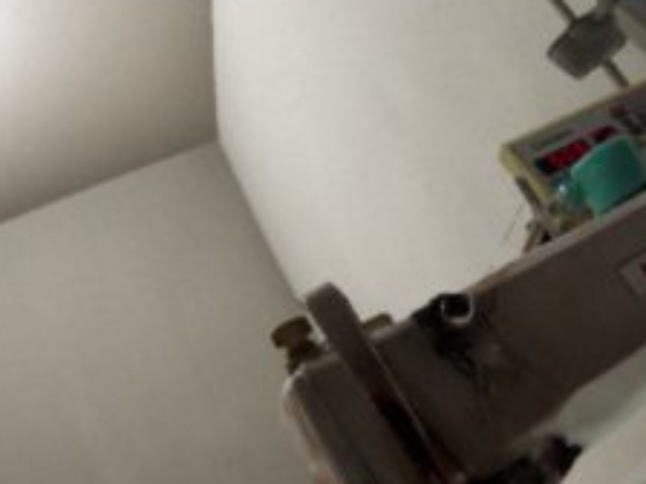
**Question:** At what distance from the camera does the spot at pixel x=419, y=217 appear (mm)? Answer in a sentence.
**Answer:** The camera's distance to the spot at pixel x=419, y=217 comes out to 1390 millimeters.

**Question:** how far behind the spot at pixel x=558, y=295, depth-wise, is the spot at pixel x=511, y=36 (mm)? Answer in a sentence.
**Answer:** How much farther the spot at pixel x=511, y=36 is than the spot at pixel x=558, y=295 from the camera: 596 millimeters.

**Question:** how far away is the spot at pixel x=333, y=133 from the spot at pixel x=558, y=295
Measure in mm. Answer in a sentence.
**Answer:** Going straight from the spot at pixel x=558, y=295 to the spot at pixel x=333, y=133 covers 1488 millimeters.

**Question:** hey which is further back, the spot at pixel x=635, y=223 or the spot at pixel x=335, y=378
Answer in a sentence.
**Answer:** In this photo, of the spot at pixel x=635, y=223 and the spot at pixel x=335, y=378, the more distant one is the spot at pixel x=635, y=223.

